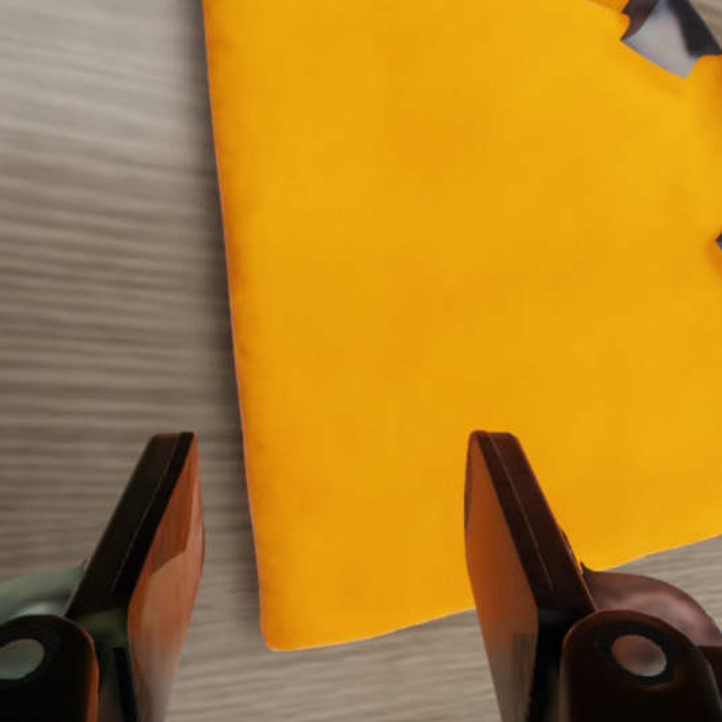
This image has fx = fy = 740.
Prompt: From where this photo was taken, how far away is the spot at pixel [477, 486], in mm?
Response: 103 millimetres

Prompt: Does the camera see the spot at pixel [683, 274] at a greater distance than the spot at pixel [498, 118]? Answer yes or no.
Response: yes

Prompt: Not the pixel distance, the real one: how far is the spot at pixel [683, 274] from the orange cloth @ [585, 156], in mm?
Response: 44 millimetres

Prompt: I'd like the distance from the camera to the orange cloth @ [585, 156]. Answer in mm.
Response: 151 millimetres

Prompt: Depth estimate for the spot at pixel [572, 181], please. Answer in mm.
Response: 153 millimetres

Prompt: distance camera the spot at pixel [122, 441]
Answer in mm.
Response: 159 millimetres

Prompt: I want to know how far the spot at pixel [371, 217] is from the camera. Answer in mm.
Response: 142 millimetres

